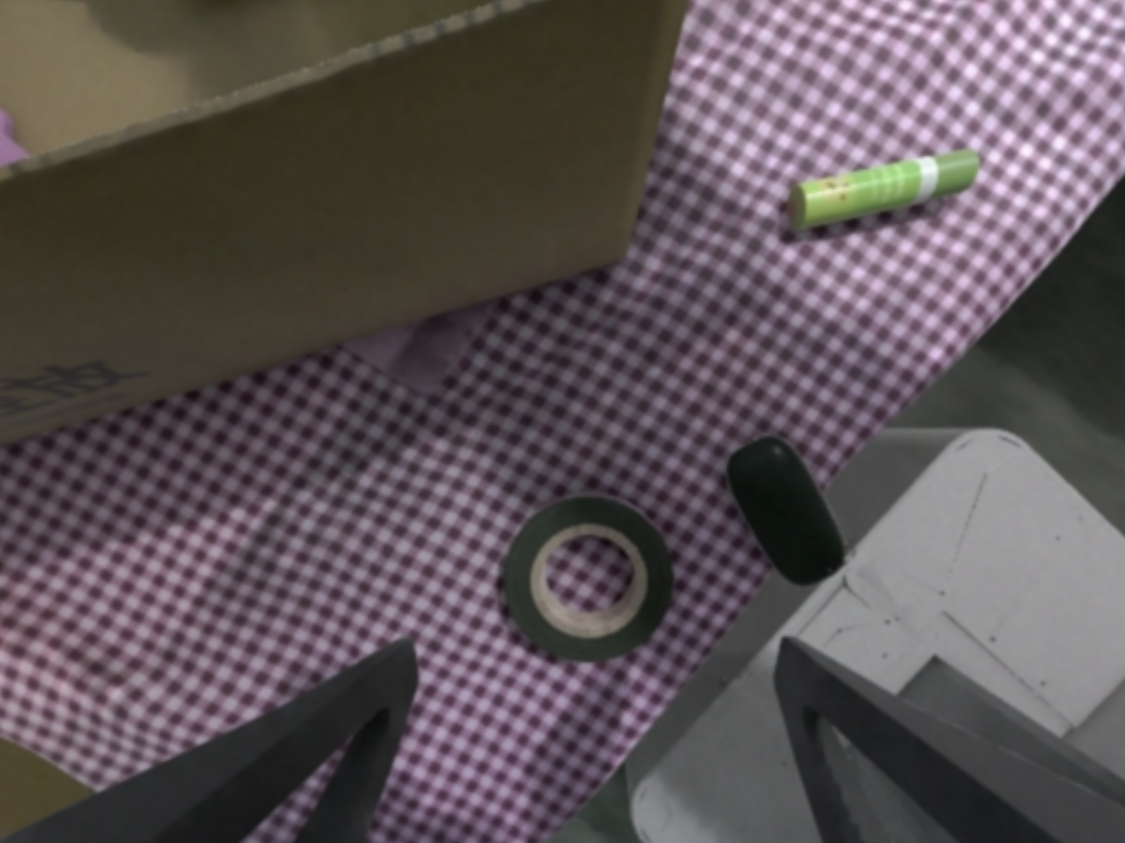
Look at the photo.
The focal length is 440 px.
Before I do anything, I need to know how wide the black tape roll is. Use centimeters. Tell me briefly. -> Side to side, the width of the black tape roll is about 6.3 centimeters.
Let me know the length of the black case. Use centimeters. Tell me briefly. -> The overall length of the black case works out to 6.1 centimeters.
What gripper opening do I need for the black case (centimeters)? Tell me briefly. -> The black case is approximately 2.9 centimeters in width.
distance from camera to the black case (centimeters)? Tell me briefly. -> The depth of the black case is 16.0 centimeters.
